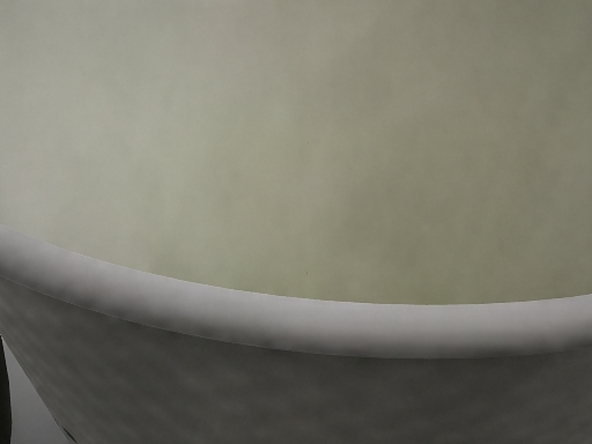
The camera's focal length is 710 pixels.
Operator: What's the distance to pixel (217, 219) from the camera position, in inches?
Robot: 5.0 inches or so.
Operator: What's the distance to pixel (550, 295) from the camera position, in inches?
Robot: 4.2 inches or so.
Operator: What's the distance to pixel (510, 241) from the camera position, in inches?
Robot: 4.5 inches or so.
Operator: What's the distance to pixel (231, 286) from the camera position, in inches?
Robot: 5.3 inches or so.
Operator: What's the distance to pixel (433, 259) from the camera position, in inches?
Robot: 5.1 inches or so.
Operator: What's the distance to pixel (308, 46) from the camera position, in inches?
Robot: 4.4 inches or so.
